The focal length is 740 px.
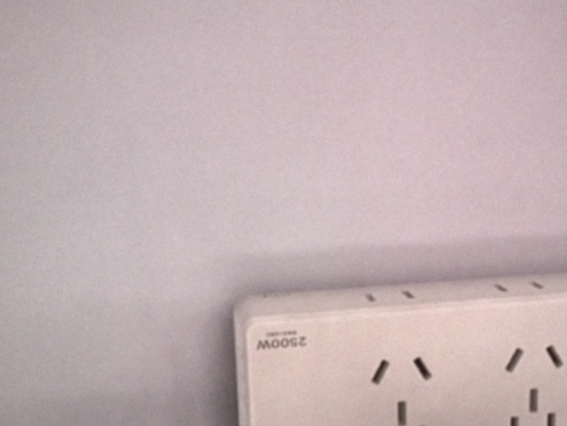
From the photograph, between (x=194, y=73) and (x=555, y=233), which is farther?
(x=555, y=233)

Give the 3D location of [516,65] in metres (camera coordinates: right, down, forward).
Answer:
(0.076, -0.048, 0.244)

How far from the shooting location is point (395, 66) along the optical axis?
0.238m

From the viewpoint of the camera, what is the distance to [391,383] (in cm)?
22.7

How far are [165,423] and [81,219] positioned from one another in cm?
7.3

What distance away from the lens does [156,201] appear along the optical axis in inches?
9.21

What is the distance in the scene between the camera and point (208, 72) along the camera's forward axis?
230 millimetres

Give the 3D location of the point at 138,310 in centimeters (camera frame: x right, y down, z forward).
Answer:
(-4.6, 3.1, 23.8)

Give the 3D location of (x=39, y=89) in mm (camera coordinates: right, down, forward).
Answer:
(-73, -37, 224)

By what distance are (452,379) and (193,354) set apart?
0.083m

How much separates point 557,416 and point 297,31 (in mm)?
148

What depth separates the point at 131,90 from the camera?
22.8cm

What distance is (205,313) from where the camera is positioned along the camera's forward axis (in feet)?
0.792

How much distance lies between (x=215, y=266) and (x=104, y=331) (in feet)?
0.134

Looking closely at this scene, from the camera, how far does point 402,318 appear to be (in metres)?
0.224

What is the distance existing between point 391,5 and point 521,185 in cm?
7.4

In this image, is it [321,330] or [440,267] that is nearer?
[321,330]

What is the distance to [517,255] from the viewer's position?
254mm

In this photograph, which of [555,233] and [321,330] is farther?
[555,233]

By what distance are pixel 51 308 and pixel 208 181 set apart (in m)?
0.063

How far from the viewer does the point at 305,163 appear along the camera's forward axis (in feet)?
0.784
